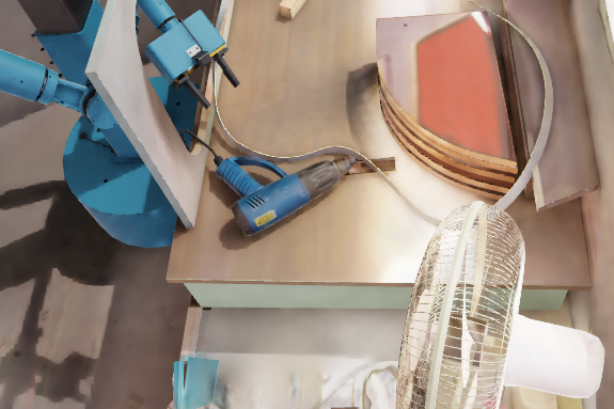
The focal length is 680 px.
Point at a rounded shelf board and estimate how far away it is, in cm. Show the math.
Location: (471, 110)
Opposite edges: (392, 103), (500, 82)
Apparent size = √((500 - 392)² + (103 - 82)²) = 110 px
True size ≈ 21.3 cm
Depth = focal length × true size / apparent size = 680 × 21.3 / 110 = 131.7 cm
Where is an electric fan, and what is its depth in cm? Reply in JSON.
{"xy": [461, 394], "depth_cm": 106.5}
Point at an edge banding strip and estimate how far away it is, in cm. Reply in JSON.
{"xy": [392, 186], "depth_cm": 138.1}
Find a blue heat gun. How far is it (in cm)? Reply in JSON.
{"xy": [270, 205], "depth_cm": 133.9}
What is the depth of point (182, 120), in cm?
226.2
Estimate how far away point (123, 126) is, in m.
1.125
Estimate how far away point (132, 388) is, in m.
2.131
